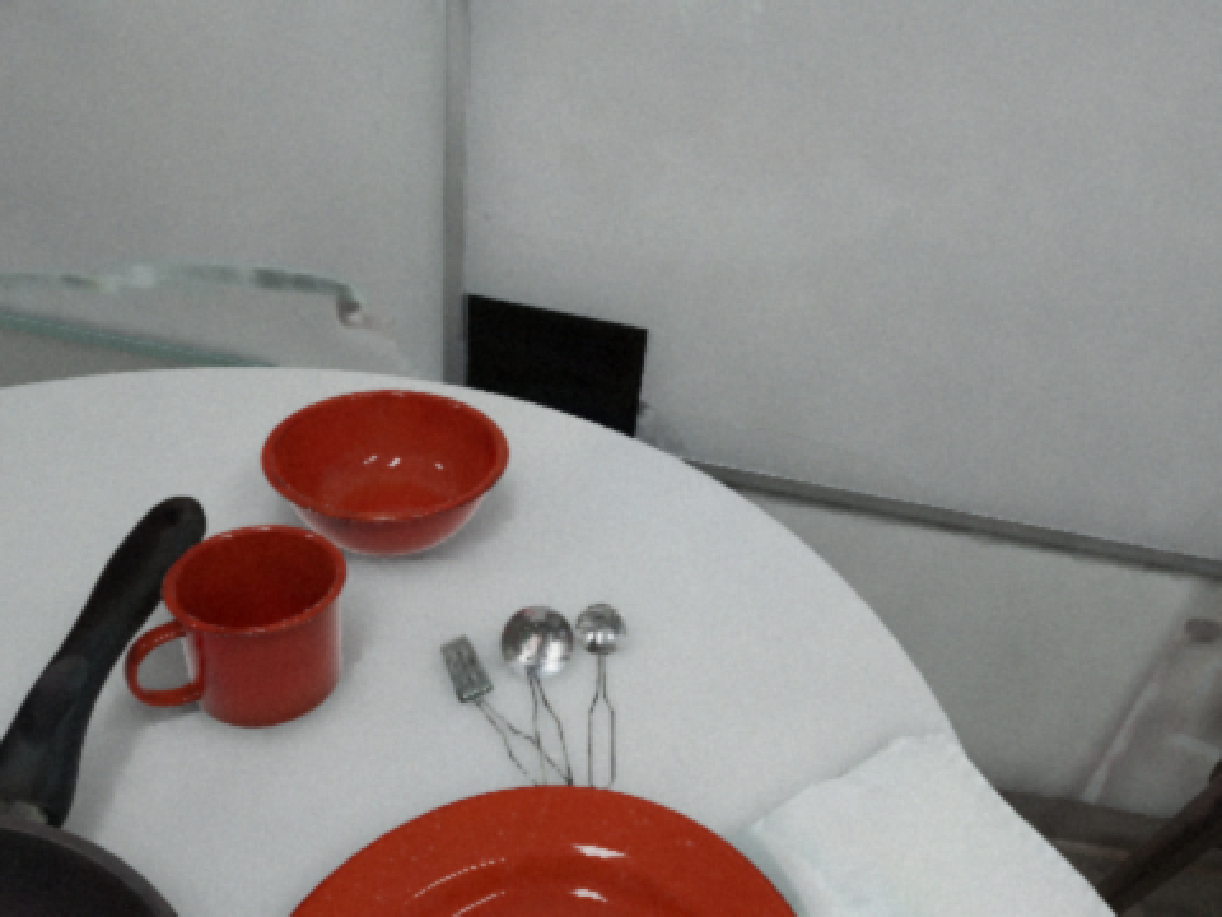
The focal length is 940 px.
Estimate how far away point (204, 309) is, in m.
1.11
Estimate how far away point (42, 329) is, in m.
1.12
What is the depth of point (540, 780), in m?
0.54
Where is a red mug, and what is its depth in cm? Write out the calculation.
Position in the image: (250, 587)
Endpoints: (228, 723), (239, 527)
Apparent size = √((239 − 228)² + (723 − 527)²) = 196 px
True size ≈ 11.0 cm
Depth = focal length × true size / apparent size = 940 × 11.0 / 196 = 52.8 cm
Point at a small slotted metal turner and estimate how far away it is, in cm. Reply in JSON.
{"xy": [477, 686], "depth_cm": 58.2}
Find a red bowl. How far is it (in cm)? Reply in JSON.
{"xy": [413, 503], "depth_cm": 71.8}
